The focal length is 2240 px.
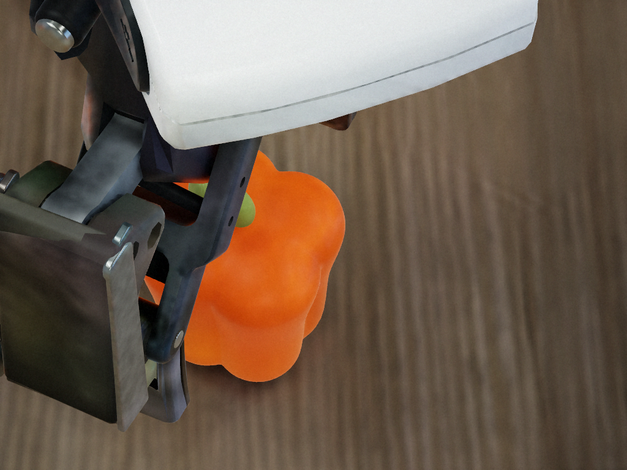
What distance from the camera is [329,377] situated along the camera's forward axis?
574 millimetres

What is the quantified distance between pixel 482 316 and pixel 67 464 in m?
0.11

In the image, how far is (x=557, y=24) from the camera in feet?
2.08

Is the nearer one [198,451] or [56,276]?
[56,276]

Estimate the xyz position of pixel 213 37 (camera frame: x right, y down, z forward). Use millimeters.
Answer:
(-15, -30, 340)

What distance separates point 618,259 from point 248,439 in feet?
0.36

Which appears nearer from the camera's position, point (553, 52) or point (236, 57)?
point (236, 57)

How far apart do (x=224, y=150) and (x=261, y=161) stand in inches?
3.15

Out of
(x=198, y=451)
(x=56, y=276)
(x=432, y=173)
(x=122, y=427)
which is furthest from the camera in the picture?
(x=432, y=173)

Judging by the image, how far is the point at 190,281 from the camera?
0.48 metres

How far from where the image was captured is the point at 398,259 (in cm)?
59.3

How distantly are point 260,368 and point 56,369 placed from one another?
10.5 cm

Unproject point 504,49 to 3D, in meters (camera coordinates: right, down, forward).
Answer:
(0.030, -0.030, 0.357)

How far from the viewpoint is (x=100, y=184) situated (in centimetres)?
43.6

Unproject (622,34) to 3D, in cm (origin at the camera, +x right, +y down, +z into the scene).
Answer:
(8.7, -5.7, 63.2)

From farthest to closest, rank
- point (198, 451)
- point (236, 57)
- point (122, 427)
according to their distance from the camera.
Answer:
1. point (198, 451)
2. point (122, 427)
3. point (236, 57)

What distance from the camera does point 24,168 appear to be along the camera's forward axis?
609 mm

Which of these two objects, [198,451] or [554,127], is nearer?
[198,451]

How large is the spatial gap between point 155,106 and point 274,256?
179 mm

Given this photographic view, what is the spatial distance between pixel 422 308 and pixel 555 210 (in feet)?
0.16

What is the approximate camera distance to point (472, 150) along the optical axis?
2.006ft

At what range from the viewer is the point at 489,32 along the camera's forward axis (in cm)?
35.1

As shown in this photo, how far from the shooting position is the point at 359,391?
57.2cm
